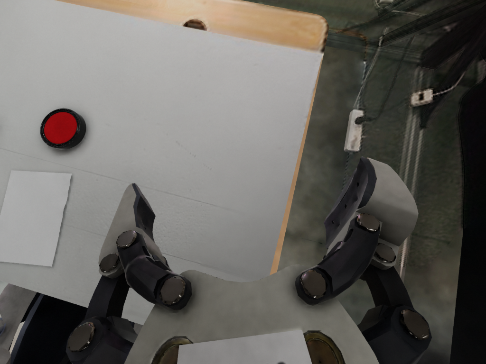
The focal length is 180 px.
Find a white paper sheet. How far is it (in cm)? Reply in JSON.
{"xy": [22, 212], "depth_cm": 29.7}
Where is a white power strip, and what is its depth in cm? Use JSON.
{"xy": [354, 124], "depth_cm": 87.7}
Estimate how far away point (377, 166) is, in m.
0.081
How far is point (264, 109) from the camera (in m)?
0.312
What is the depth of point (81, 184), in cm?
30.3
